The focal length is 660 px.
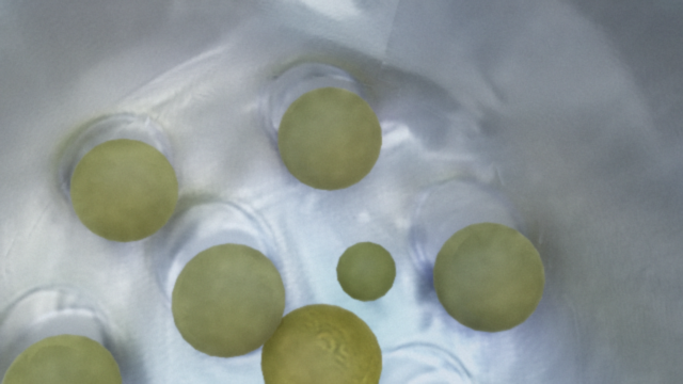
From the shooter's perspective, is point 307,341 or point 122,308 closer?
point 307,341

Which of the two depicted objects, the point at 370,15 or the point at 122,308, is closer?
the point at 370,15

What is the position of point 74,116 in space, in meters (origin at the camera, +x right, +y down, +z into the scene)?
(-0.086, -0.024, 0.213)

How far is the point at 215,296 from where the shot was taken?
0.649 feet

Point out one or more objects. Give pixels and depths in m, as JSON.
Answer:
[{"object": "filling ball", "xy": [365, 276], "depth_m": 0.209}, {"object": "olive-yellow ball", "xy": [107, 180], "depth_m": 0.202}]

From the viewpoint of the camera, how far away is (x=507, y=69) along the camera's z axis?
0.650 feet

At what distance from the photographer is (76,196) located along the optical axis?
0.676ft

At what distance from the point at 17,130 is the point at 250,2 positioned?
7.9cm

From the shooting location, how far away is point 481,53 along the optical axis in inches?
7.84

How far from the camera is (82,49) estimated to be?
192 mm

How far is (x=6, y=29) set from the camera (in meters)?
0.172

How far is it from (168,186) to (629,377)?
6.05 inches

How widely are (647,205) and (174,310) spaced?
0.142m

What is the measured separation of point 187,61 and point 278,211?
0.060 m

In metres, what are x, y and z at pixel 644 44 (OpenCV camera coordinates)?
(0.074, -0.036, 0.161)

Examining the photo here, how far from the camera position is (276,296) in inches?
8.13

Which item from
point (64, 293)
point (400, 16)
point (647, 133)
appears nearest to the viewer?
point (647, 133)

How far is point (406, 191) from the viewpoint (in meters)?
0.238
